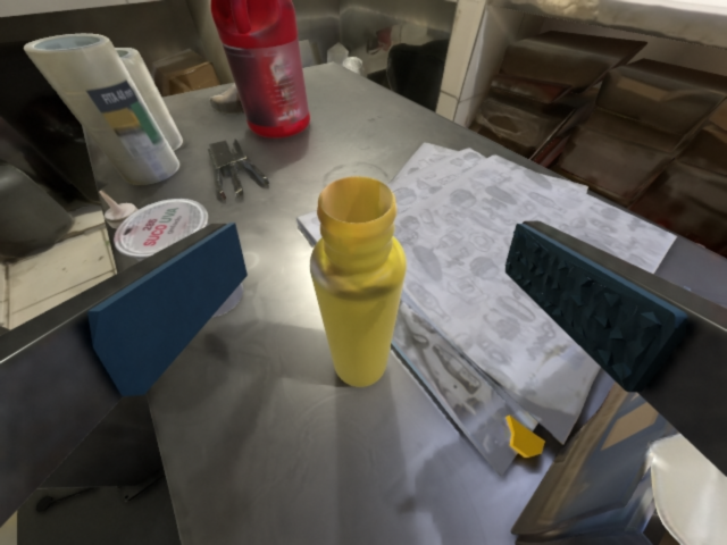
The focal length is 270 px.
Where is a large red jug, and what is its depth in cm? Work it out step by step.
Pixel: (260, 60)
Opposite edges: (230, 71), (300, 61)
Apparent span = √((300 - 230)² + (71 - 61)²) = 71 px
Actual span ≈ 12.6 cm
Distance = focal length × actual span / apparent span = 270 × 12.6 / 71 = 47.9 cm
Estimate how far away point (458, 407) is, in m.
0.25
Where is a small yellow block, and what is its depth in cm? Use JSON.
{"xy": [525, 437], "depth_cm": 22.9}
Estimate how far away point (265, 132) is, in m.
0.55
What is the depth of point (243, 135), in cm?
57.3
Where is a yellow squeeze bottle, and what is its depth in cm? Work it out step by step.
Pixel: (347, 278)
Opposite edges: (312, 281), (403, 281)
Apparent span = 403 - 312 = 91 px
Actual span ≈ 4.8 cm
Distance = focal length × actual span / apparent span = 270 × 4.8 / 91 = 14.2 cm
